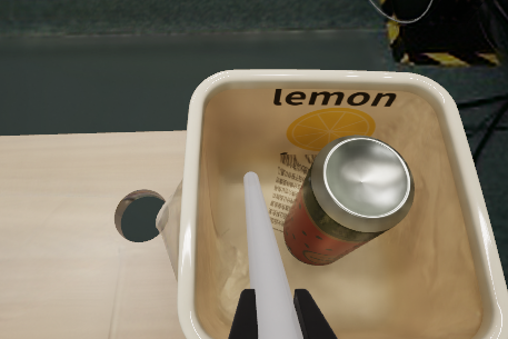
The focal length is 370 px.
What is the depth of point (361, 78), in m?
0.224
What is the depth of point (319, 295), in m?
0.303
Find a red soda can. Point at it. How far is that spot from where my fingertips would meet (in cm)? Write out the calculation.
Where the fingertips would meet: at (273, 302), depth ≈ 10.1 cm
Red soda can: at (370, 183), depth ≈ 20.3 cm
Forward = object depth − fingertip depth = 20.3 − 10.1 = 10.2 cm
Right of the fingertips ≈ 6.2 cm
Down from the fingertips ≈ -2.4 cm
Distance = √(forward² + right² + down²) = √(10.2² + 6.2² + (-2.4)²) = 12.2 cm
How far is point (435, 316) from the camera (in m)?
0.223
